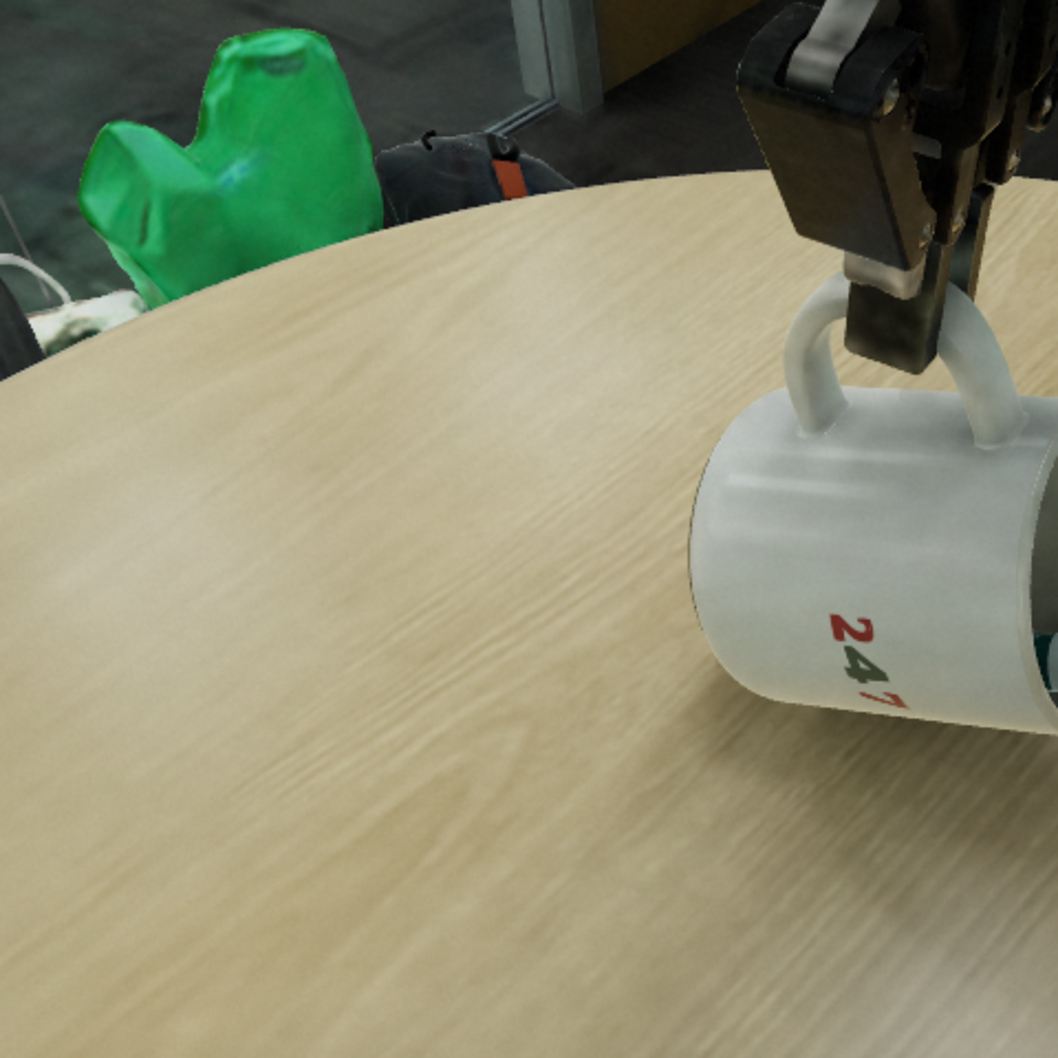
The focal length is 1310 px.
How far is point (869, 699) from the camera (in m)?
0.36
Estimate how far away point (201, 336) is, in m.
0.59
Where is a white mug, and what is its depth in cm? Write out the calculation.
Position in the image: (880, 525)
Opposite edges: (903, 716), (956, 286)
Apparent size = √((956 − 903)² + (716 − 286)²) = 433 px
Physical size ≈ 11.6 cm
Depth = focal length × physical size ÷ apparent size = 1310 × 11.6 ÷ 433 = 35.1 cm
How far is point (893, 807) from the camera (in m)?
0.40
